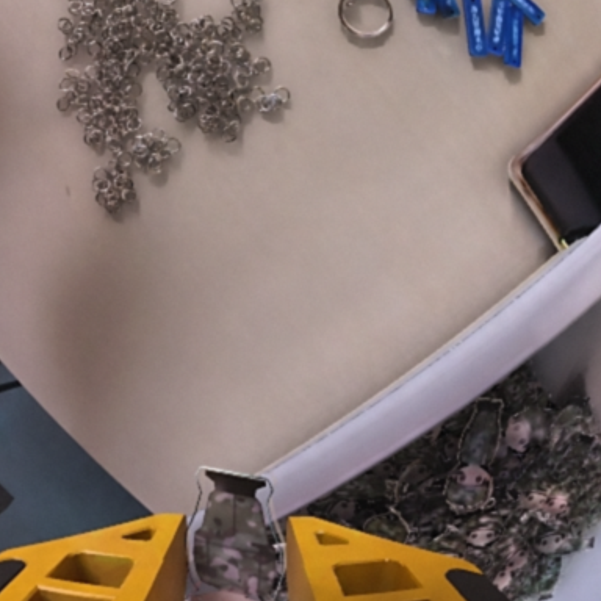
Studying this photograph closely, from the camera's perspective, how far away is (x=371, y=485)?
22.5 cm

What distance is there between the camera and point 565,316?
13.0 centimetres

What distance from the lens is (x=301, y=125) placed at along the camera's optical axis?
7.93 inches

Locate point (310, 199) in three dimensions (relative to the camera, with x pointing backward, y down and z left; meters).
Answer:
(-0.212, -0.045, -0.005)

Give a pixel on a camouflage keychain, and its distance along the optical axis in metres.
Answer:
[230, 521], 0.080 metres

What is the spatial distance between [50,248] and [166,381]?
0.301 feet

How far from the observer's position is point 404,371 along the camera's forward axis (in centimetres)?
23.8

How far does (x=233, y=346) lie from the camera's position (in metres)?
0.233

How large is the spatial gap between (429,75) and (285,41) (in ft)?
0.217

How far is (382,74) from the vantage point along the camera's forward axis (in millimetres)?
194

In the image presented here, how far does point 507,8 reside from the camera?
178 mm

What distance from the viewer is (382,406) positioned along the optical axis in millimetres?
142

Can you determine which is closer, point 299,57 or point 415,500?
point 299,57

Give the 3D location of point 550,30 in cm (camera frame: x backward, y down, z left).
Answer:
(-18.5, -12.9, -12.5)

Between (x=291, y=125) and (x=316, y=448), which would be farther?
(x=291, y=125)

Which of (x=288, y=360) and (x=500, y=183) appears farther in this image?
(x=288, y=360)

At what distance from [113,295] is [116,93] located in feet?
0.325
